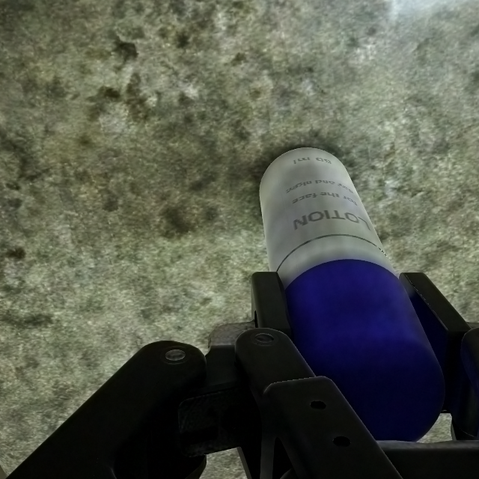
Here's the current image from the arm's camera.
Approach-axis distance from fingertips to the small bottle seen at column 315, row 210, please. 16 mm
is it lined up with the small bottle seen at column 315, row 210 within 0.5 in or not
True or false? false
